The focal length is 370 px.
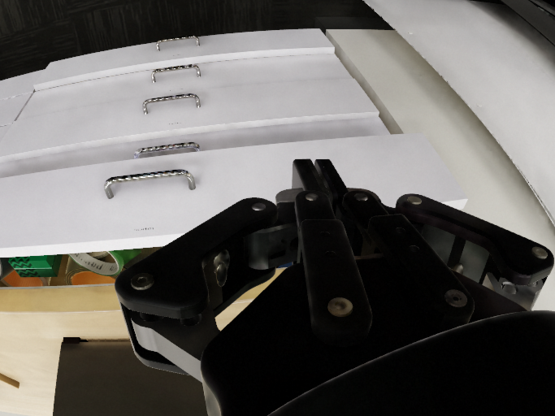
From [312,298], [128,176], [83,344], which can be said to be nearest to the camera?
[312,298]

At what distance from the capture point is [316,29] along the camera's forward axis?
0.911 meters

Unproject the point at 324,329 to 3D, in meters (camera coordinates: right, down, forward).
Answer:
(0.009, 0.024, 0.069)

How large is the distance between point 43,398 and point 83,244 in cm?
68.2

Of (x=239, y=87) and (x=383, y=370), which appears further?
(x=239, y=87)

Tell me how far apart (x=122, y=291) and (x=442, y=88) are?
0.819 m

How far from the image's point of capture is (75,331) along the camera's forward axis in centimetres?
41.6

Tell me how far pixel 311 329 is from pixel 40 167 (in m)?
0.649

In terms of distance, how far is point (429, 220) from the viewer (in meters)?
0.116

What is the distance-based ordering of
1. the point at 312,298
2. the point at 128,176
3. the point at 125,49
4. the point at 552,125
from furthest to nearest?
1. the point at 125,49
2. the point at 552,125
3. the point at 128,176
4. the point at 312,298

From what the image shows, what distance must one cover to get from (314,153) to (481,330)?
438mm

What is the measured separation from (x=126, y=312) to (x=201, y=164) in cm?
37.6

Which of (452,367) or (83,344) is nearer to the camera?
(452,367)

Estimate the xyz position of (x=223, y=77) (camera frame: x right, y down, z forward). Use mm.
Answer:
(-113, -281, 747)

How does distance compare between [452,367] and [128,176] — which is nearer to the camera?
[452,367]

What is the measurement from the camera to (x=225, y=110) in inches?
25.33

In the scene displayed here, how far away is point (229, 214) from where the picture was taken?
112 mm

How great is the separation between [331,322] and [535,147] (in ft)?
2.271

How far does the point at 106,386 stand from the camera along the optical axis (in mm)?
391

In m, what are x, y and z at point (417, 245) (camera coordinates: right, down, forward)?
(0.037, 0.010, 0.091)

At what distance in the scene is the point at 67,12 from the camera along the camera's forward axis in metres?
0.840

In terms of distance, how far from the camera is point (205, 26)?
0.980m

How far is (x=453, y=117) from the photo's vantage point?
0.656 m
